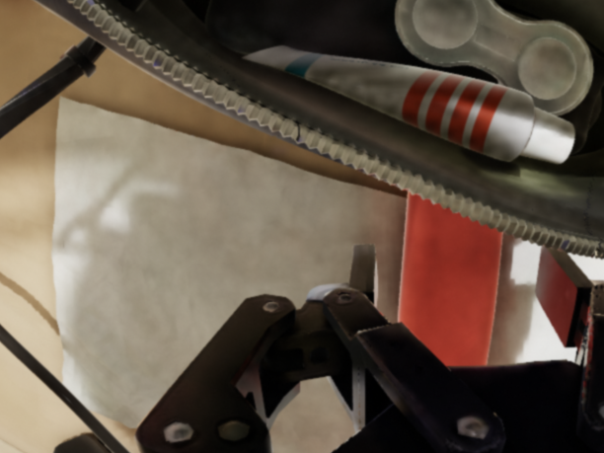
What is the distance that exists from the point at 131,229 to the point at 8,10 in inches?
5.10

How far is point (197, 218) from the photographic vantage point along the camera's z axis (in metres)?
0.205

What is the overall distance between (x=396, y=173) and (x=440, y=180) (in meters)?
0.030

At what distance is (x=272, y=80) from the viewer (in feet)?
0.482

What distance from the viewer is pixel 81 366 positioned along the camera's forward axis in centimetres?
24.5

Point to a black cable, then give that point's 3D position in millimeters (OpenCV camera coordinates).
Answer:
(42,371), at (-122, 70, 192)

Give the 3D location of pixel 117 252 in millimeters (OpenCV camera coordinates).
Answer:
(-91, 15, 220)

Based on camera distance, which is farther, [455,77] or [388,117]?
[388,117]

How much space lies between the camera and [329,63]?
0.115 m

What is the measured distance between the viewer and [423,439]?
0.076 m

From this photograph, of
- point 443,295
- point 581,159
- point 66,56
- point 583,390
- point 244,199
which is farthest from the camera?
point 244,199

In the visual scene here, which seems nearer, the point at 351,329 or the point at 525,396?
the point at 525,396

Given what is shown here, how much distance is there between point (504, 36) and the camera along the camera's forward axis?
0.120 meters

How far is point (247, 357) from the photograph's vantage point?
0.324 ft

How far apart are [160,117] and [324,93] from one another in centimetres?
7.7

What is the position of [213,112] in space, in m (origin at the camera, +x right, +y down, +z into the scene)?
(-0.038, -0.046, 0.190)

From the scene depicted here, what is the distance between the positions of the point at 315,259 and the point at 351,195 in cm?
3.3

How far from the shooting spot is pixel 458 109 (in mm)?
110
